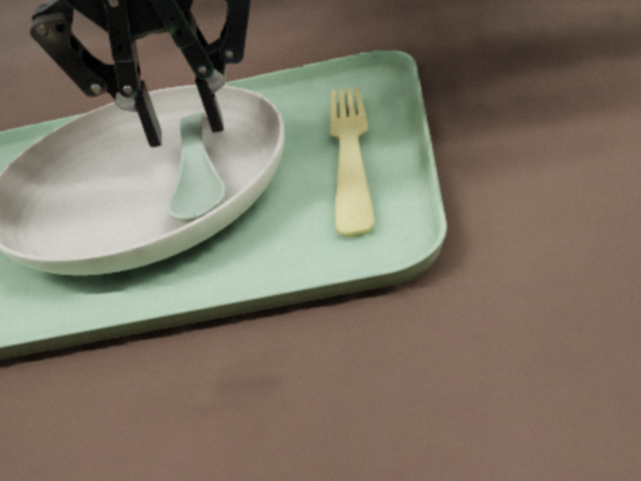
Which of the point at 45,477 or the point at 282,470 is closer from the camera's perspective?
the point at 282,470

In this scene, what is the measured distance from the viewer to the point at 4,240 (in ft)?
1.969

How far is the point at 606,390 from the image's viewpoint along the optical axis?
0.416 metres

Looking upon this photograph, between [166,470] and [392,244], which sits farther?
[392,244]

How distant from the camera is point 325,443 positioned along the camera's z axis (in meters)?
0.431

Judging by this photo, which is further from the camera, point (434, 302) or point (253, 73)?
point (253, 73)

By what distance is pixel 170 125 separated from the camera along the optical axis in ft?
2.266

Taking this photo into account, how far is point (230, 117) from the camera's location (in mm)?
672

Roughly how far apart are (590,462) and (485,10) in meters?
0.458

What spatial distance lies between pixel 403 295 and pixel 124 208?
0.690 ft

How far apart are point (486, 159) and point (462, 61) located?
137mm

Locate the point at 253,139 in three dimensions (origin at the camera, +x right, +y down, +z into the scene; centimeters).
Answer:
(-4.4, -6.7, 64.6)

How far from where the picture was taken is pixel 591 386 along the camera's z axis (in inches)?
16.55

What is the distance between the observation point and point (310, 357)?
0.480 m

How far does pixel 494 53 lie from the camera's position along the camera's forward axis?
0.695 metres

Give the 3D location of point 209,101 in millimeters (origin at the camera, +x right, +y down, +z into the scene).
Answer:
(-69, -87, 608)

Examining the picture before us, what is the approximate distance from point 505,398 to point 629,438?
58 millimetres
